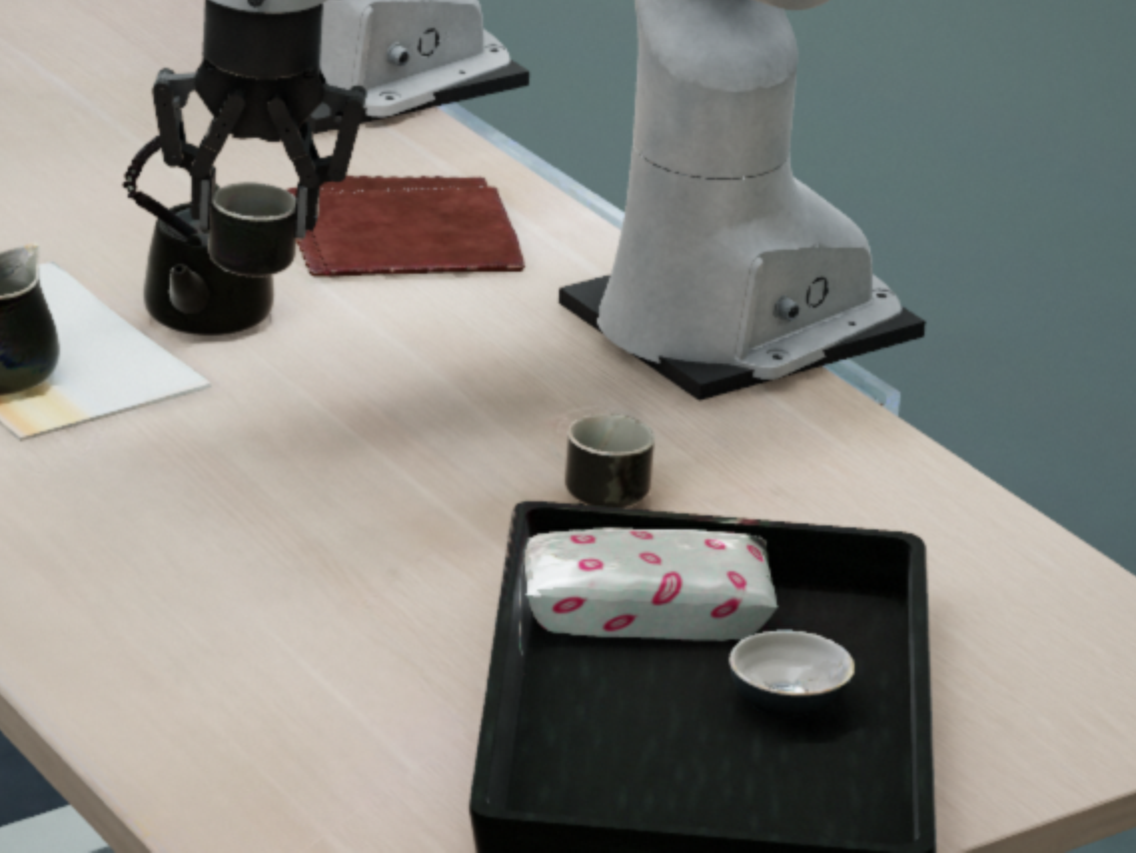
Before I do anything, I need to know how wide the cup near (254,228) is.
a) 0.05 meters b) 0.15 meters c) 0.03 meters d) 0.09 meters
a
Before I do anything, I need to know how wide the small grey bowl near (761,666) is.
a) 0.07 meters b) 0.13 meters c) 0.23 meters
a
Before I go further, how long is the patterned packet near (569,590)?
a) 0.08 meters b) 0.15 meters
b
